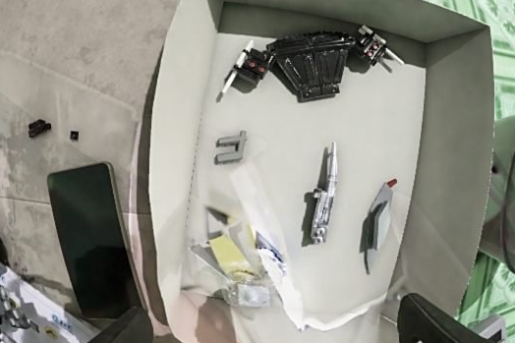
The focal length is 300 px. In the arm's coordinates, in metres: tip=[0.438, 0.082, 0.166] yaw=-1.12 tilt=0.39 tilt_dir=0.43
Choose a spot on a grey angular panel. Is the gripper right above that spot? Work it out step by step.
Grey angular panel: at (384, 205)
Where the gripper would land: (266, 223)
Offset right in the image ≈ 0.097 m
Offset up in the image ≈ 0.011 m
Image right, in the arm's axes = (cos(yaw), sin(yaw)) = (cos(-1.12), sin(-1.12)) = (0.436, -0.900)
Image up, in the arm's axes = (-sin(yaw), cos(yaw)) = (0.900, 0.436)
Move = offset right × image right + offset up × image up = 0.097 × (0.436, -0.900) + 0.011 × (0.900, 0.436) = (0.052, -0.083) m
Goal = tip + move = (0.438, 0.082) + (0.052, -0.083) = (0.490, -0.001) m
Distance to move = √(0.052² + (-0.083)²) = 0.098 m
Lined up (within 0.02 m)? 0.098 ≥ 0.02, so no
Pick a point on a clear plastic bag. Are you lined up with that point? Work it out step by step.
Clear plastic bag: at (246, 273)
Where the gripper would land: (266, 223)
Offset right in the image ≈ -0.018 m
Offset up in the image ≈ -0.037 m
Image right, in the arm's axes = (cos(yaw), sin(yaw)) = (cos(-1.12), sin(-1.12)) = (0.436, -0.900)
Image up, in the arm's axes = (-sin(yaw), cos(yaw)) = (0.900, 0.436)
Move = offset right × image right + offset up × image up = -0.018 × (0.436, -0.900) + (-0.037) × (0.900, 0.436) = (-0.041, 0.000) m
Goal = tip + move = (0.438, 0.082) + (-0.041, 0.000) = (0.397, 0.082) m
Distance to move = √((-0.041)² + 0.000²) = 0.041 m
Lined up (within 0.02 m)? 0.041 ≥ 0.02, so no
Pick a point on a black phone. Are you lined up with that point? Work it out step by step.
Black phone: at (93, 265)
Where the gripper would land: (266, 223)
Offset right in the image ≈ -0.160 m
Offset up in the image ≈ -0.041 m
Image right, in the arm's axes = (cos(yaw), sin(yaw)) = (cos(-1.12), sin(-1.12)) = (0.436, -0.900)
Image up, in the arm's axes = (-sin(yaw), cos(yaw)) = (0.900, 0.436)
Move = offset right × image right + offset up × image up = -0.160 × (0.436, -0.900) + (-0.041) × (0.900, 0.436) = (-0.107, 0.126) m
Goal = tip + move = (0.438, 0.082) + (-0.107, 0.126) = (0.331, 0.208) m
Distance to move = √((-0.107)² + 0.126²) = 0.165 m
Lined up (within 0.02 m)? 0.165 ≥ 0.02, so no
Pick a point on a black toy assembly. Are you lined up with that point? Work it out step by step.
Black toy assembly: at (256, 59)
Where the gripper would land: (266, 223)
Offset right in the image ≈ -0.004 m
Offset up in the image ≈ 0.130 m
Image right, in the arm's axes = (cos(yaw), sin(yaw)) = (cos(-1.12), sin(-1.12)) = (0.436, -0.900)
Image up, in the arm's axes = (-sin(yaw), cos(yaw)) = (0.900, 0.436)
Move = offset right × image right + offset up × image up = -0.004 × (0.436, -0.900) + 0.130 × (0.900, 0.436) = (0.115, 0.060) m
Goal = tip + move = (0.438, 0.082) + (0.115, 0.060) = (0.553, 0.142) m
Distance to move = √(0.115² + 0.060²) = 0.130 m
Lined up (within 0.02 m)? 0.130 ≥ 0.02, so no
